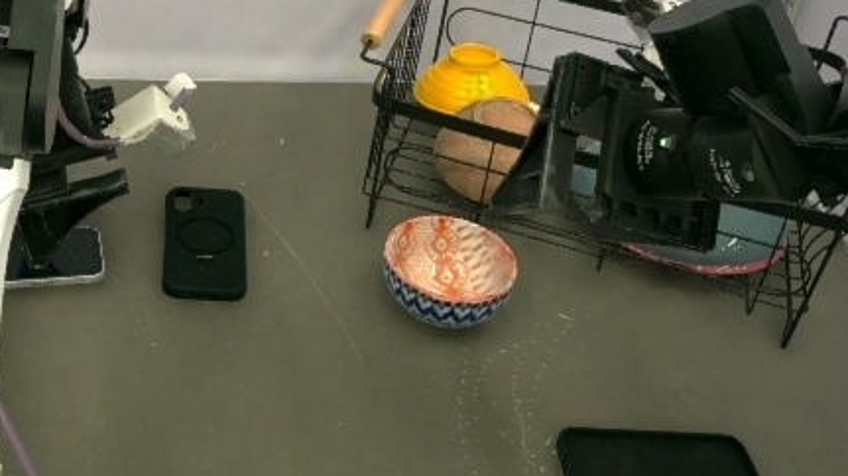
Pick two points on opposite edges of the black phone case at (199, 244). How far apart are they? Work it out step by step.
True span ≈ 7.7 cm
Endpoints: (163, 244), (247, 244)
Apparent span = 247 − 163 = 84 px
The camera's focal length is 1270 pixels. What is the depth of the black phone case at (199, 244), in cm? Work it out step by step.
Distance from the camera = focal length × true span ÷ apparent span = 1270 × 7.7 ÷ 84 = 116.4 cm
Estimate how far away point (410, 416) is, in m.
1.018
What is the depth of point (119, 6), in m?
1.416
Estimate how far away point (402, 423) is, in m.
1.010
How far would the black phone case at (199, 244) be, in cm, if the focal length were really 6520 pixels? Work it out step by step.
Distance from the camera = focal length × true span ÷ apparent span = 6520 × 7.7 ÷ 84 = 597.7 cm
